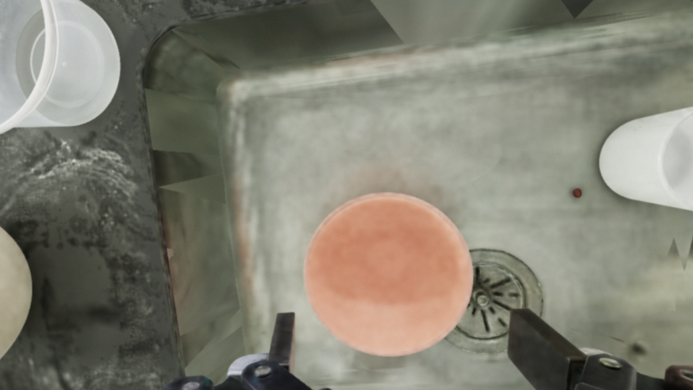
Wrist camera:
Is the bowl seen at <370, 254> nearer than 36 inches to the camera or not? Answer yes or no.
Yes.
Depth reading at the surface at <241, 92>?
16.4 inches.
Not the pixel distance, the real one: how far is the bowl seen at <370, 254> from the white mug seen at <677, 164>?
11.6 inches.
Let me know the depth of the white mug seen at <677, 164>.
14.9 inches.
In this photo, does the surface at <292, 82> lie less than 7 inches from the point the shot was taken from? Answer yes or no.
No.
